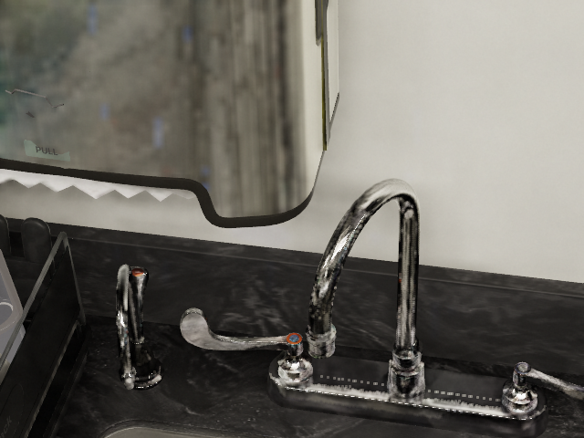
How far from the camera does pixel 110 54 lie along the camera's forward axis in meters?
0.99

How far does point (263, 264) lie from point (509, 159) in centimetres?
25.3

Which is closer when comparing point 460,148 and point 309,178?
point 309,178

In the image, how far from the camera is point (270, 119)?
101.4cm

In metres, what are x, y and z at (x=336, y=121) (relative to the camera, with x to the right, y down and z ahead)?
(0.037, -0.081, 1.263)

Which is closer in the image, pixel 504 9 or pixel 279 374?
pixel 504 9

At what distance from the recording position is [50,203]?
1395 millimetres

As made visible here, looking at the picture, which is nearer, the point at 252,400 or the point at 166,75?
the point at 166,75

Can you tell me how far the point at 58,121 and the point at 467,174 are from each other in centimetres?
39.0

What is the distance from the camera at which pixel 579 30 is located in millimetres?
1155

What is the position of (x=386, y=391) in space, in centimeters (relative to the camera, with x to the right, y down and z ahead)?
(8.4, 15.3, 135.5)

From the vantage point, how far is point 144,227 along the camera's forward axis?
1393 mm

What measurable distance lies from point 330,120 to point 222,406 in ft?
1.15

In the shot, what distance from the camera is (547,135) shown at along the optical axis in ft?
4.04

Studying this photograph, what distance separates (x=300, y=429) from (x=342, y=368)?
0.224ft

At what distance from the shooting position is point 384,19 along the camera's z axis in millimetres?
1184

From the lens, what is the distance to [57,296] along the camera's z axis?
1.30m

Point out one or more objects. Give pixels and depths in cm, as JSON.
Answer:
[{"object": "gooseneck tap spout", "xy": [409, 221], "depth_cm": 120.8}, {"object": "tap lever handle", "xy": [196, 330], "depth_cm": 133.0}, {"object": "faucet lever handle", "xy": [550, 382], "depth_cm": 130.1}]
